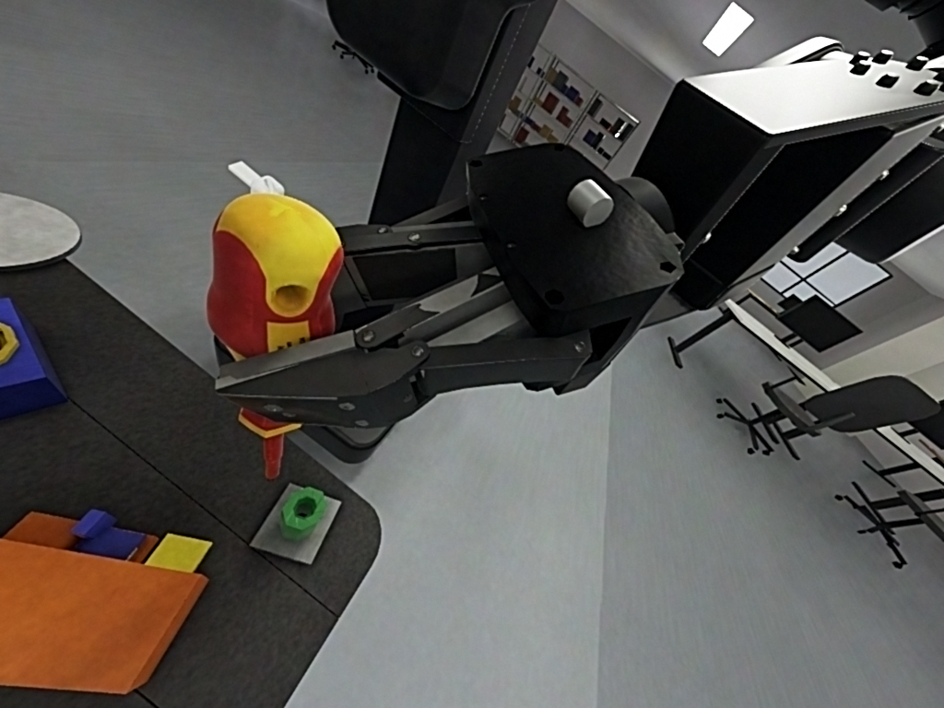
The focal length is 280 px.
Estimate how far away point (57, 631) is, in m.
0.160
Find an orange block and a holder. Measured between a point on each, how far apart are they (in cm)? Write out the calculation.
Orange block: pixel (77, 579), depth: about 17.3 cm
Holder: pixel (286, 530), depth: about 23.3 cm
Offset across the image: about 8.9 cm
Depth offset = 23.3 - 17.3 = 6.0 cm
Total distance = sqrt(offset across the image^2 + depth offset^2) = sqrt(8.9^2 + 6.0^2) = 10.7 cm
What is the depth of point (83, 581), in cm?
17.4
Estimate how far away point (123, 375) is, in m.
0.276
